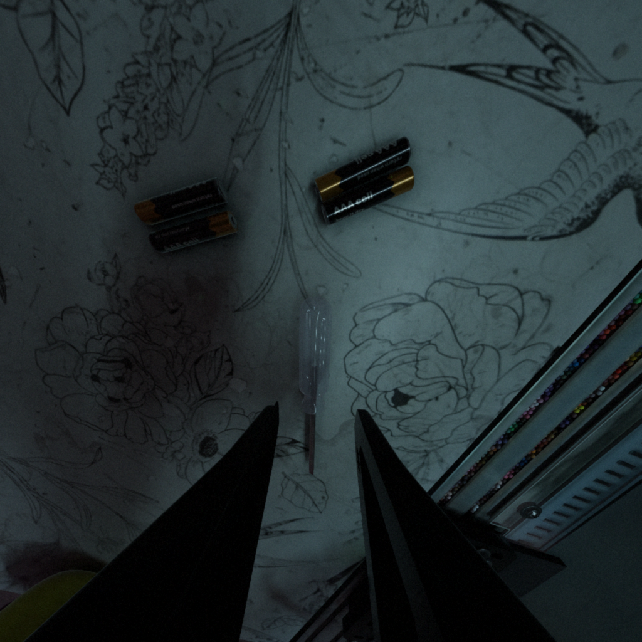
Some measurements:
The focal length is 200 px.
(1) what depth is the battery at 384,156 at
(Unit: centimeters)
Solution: 8.7 centimeters
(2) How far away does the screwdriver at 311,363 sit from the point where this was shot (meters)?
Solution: 0.112 meters
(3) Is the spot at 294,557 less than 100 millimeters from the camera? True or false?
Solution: false
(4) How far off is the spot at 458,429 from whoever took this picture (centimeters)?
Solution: 14.9 centimeters
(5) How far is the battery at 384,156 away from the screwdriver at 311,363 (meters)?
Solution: 0.104 meters
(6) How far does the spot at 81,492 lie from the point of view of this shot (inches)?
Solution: 6.9 inches
